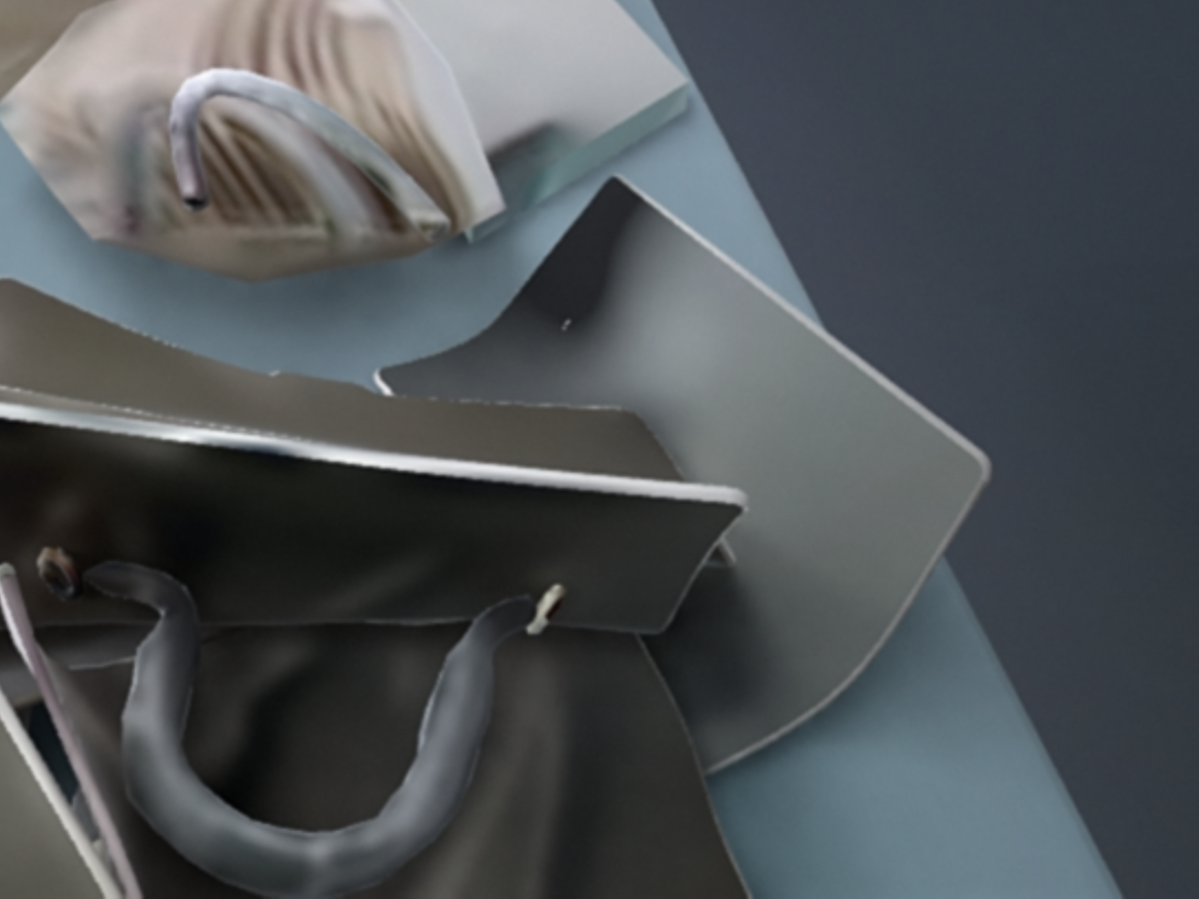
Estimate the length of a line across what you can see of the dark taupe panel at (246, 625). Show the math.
True size ≈ 11.9 cm
Opposite edges: (217, 878), (269, 437)
Size in pixels = √((269 − 217)² + (878 − 437)²) = 444 px
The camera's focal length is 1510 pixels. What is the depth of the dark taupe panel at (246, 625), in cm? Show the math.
Depth = focal length × true size / size in pixels = 1510 × 11.9 / 444 = 40.5 cm
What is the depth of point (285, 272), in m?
0.676
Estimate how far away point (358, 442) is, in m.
0.571
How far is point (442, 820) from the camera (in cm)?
42.2
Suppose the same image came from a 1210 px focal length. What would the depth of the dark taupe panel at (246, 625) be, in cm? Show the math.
Depth = focal length × true size / size in pixels = 1210 × 11.9 / 444 = 32.4 cm
